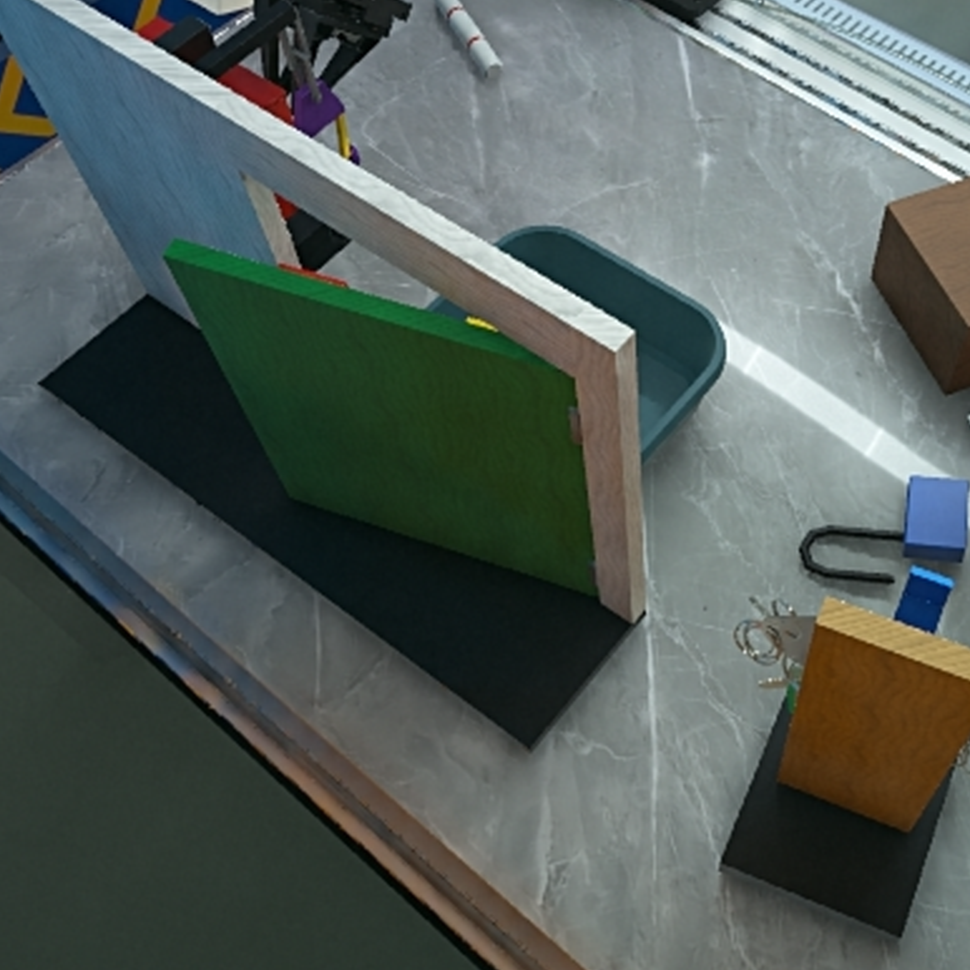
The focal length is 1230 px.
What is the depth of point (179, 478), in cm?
92.6
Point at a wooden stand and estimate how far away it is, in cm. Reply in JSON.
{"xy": [797, 833], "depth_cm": 78.4}
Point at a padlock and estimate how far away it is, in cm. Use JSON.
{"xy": [943, 531], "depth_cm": 88.8}
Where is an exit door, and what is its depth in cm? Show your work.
Position in the image: (332, 395)
Endpoints: (27, 81), (645, 592)
Size in the image = sqrt((645 - 27)**2 + (592 - 81)**2) = 802 px
Actual size ~ 53.8 cm
Distance = focal length * actual size / size in the image = 1230 * 53.8 / 802 = 82.5 cm
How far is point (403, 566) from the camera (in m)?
0.888
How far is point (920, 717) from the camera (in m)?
0.629
